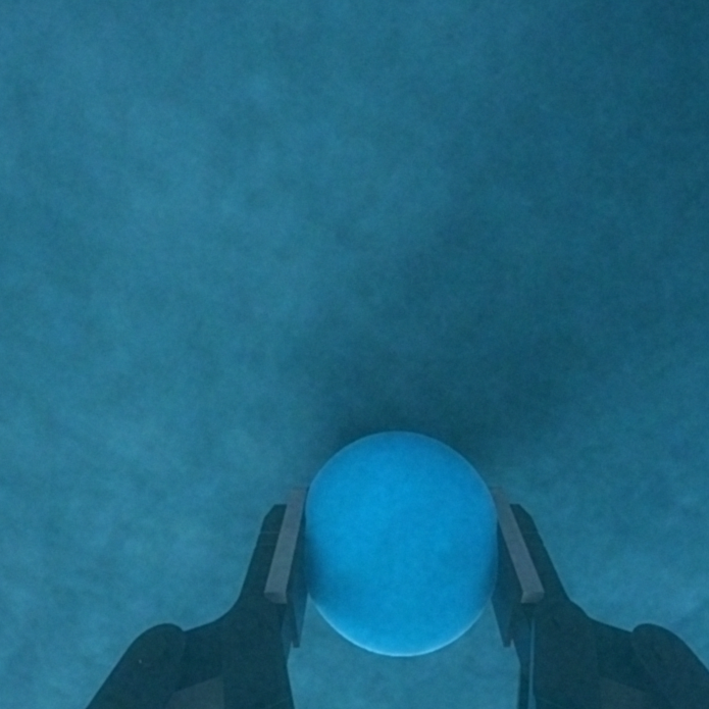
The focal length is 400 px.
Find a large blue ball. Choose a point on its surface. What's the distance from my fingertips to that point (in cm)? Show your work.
Where the fingertips would meet: at (396, 515), depth ≈ 12.9 cm
Large blue ball: at (382, 533), depth ≈ 9.8 cm
Ahead = object depth − fingertip depth = 9.8 − 12.9 = -3.1 cm
Right of the fingertips ≈ -0.5 cm
Down from the fingertips ≈ -0.8 cm
Distance = √(ahead² + right² + down²) = √((-3.1)² + (-0.5)² + (-0.8)²) = 3.2 cm
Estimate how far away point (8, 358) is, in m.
0.135
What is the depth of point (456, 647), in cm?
20.0
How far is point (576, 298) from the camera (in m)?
0.128
